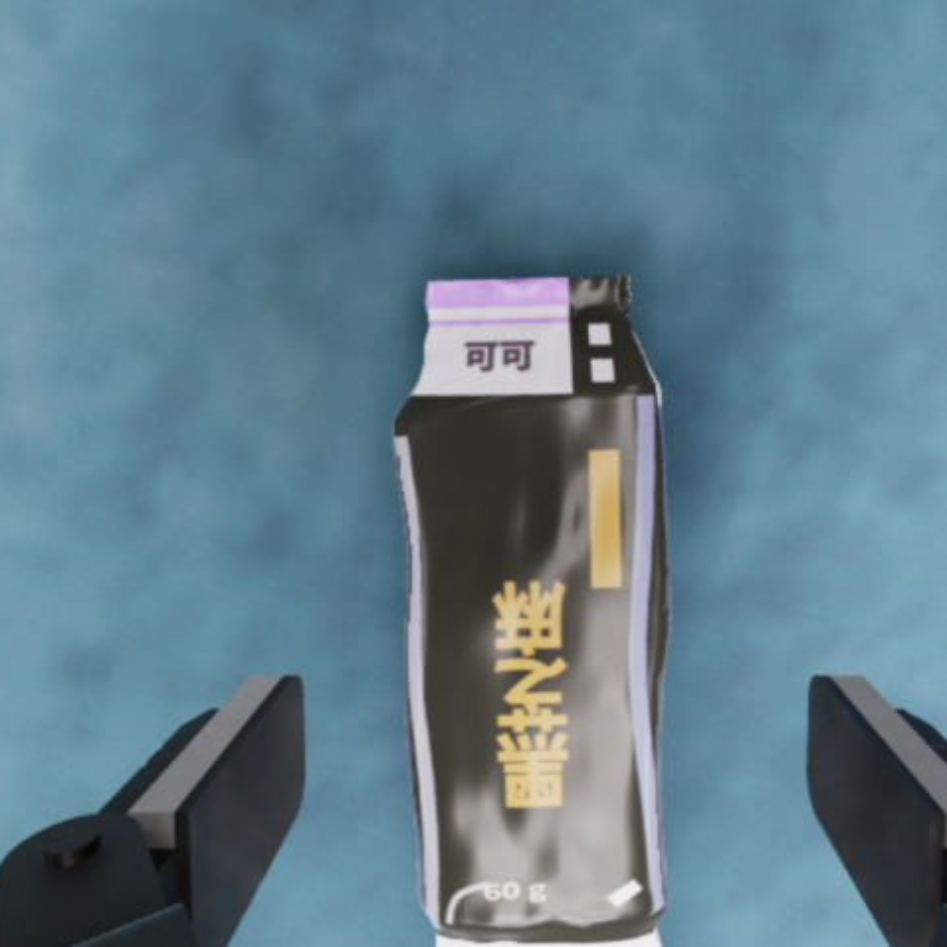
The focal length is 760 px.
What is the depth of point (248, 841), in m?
0.097
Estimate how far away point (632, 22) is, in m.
0.174
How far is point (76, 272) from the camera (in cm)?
17.8
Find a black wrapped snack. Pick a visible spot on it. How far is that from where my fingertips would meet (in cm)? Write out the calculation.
Where the fingertips would meet: at (555, 721), depth ≈ 12.3 cm
Black wrapped snack: at (581, 611), depth ≈ 14.4 cm
Forward = object depth − fingertip depth = 14.4 − 12.3 = 2.1 cm
Right of the fingertips ≈ 0.5 cm
Down from the fingertips ≈ -1.2 cm
Straight-line distance = √(forward² + right² + down²) = √(2.1² + 0.5² + (-1.2)²) = 2.5 cm
